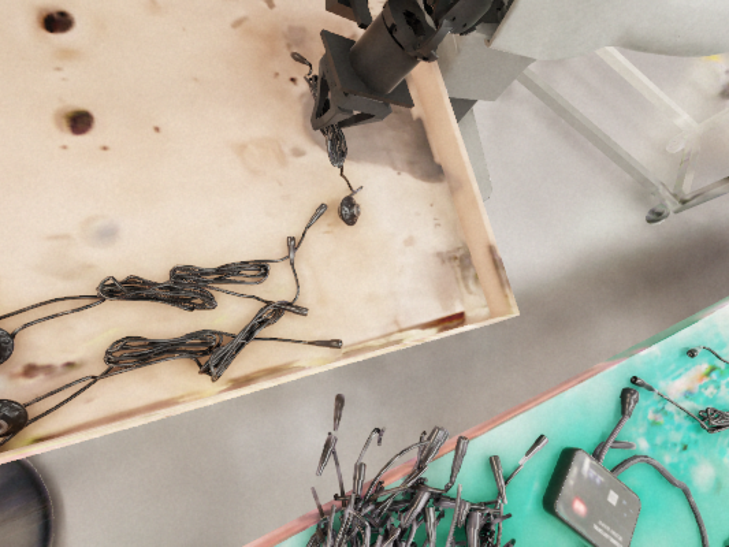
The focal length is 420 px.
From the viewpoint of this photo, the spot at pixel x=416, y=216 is 24.4 inches away.
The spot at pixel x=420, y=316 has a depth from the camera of 22.9 inches.
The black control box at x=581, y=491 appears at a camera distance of 16.7 inches.
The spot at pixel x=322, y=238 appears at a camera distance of 22.2 inches.
